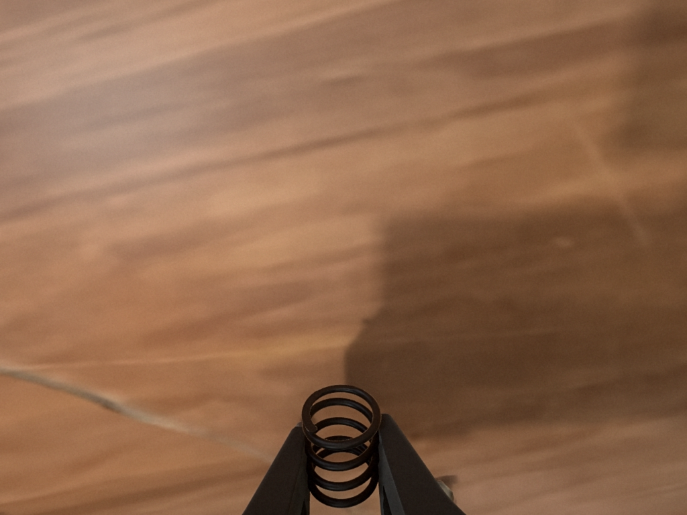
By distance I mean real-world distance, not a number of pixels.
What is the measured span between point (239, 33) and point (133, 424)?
0.115m

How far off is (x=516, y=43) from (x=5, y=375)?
157 mm

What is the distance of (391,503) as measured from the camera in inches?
3.14

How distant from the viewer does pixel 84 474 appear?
0.476 feet

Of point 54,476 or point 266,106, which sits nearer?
point 266,106

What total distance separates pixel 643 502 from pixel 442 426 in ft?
0.278

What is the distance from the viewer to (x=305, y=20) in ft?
0.295

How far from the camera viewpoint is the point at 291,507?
0.075 meters

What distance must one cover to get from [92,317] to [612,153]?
136 millimetres

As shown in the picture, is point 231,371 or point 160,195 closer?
point 160,195

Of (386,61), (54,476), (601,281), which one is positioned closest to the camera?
(386,61)

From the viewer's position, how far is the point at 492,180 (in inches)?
4.15

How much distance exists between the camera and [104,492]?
0.149 meters

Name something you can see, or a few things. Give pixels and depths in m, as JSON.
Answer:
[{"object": "black coil spring", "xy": [375, 416], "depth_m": 0.094}]

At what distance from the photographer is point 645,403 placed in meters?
0.138

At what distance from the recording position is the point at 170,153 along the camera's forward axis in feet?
0.331

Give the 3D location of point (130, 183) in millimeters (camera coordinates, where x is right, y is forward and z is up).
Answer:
(-49, 104, 17)

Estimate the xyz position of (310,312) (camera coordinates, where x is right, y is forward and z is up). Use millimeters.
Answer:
(-9, 120, -15)
